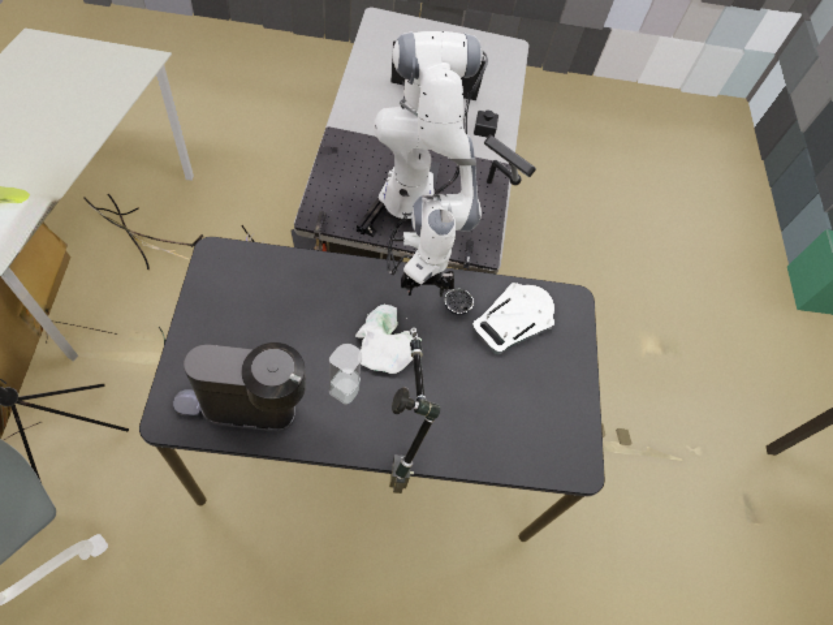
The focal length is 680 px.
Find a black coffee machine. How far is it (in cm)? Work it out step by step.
Location: (233, 400)
Endpoints: (188, 377), (305, 390)
Apparent size = sqrt((305 - 188)**2 + (390 - 377)**2) = 118 px
True size ~ 27.9 cm
Distance from the camera = focal length * true size / apparent size = 680 * 27.9 / 118 = 160.8 cm
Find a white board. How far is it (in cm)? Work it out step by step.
Location: (518, 311)
Endpoints: (497, 300), (533, 336)
Apparent size = sqrt((533 - 497)**2 + (336 - 300)**2) = 51 px
True size ~ 16.1 cm
Distance from the camera = focal length * true size / apparent size = 680 * 16.1 / 51 = 214.7 cm
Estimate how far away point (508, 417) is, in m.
1.975
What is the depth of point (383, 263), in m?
2.194
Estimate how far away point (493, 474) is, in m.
1.885
